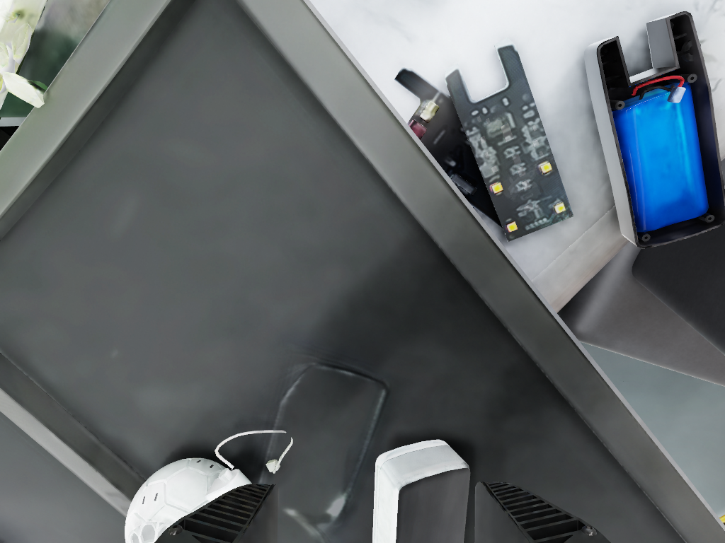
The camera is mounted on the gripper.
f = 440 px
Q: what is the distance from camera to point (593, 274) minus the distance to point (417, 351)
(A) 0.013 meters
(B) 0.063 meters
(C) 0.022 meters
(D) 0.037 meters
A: (B) 0.063 meters
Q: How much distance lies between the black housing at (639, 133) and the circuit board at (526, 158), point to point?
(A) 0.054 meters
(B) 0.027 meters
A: (A) 0.054 meters
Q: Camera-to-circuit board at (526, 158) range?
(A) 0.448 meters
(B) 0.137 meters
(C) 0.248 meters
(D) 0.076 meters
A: (C) 0.248 meters
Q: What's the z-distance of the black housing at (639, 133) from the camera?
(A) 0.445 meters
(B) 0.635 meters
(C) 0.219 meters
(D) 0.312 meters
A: (C) 0.219 meters
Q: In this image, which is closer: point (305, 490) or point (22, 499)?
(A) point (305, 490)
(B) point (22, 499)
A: (A) point (305, 490)
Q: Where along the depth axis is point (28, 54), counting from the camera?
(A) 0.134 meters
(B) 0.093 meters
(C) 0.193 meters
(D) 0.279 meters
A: (D) 0.279 meters
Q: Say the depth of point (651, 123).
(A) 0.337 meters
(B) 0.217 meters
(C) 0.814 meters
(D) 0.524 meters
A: (B) 0.217 meters
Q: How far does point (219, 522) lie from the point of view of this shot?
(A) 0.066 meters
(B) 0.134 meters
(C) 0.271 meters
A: (B) 0.134 meters
